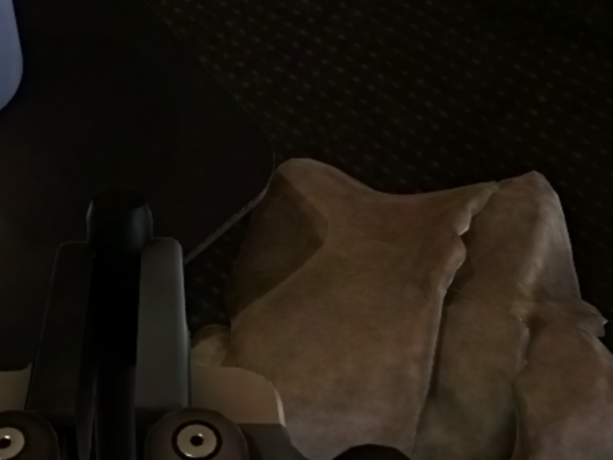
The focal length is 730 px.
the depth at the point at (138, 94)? around 30.6 cm
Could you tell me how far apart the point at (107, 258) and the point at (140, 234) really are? around 0.6 cm
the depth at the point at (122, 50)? around 30.9 cm
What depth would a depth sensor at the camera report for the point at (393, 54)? around 110.5 cm
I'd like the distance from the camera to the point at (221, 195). around 30.2 cm
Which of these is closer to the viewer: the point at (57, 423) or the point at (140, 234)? the point at (57, 423)
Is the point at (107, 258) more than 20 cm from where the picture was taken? nope
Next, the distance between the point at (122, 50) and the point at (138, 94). around 2.2 cm
